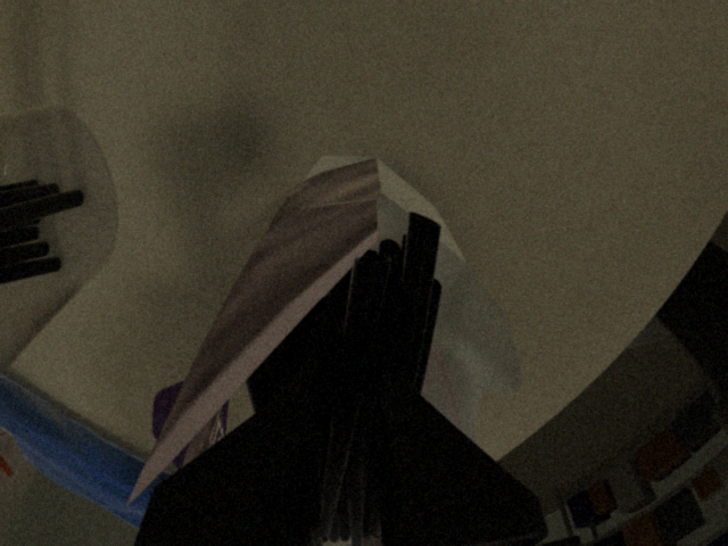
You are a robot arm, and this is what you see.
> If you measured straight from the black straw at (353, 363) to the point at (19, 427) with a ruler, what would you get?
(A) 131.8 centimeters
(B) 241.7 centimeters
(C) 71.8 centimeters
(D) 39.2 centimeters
(D)
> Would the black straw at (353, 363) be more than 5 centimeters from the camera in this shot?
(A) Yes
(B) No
(A)
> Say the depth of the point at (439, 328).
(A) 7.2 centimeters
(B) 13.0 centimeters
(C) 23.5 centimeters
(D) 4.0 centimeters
(B)
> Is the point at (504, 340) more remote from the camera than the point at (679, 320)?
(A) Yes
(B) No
(B)
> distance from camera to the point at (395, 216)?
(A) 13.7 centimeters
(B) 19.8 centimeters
(A)
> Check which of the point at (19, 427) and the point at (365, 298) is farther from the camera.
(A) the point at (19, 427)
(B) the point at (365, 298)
(A)
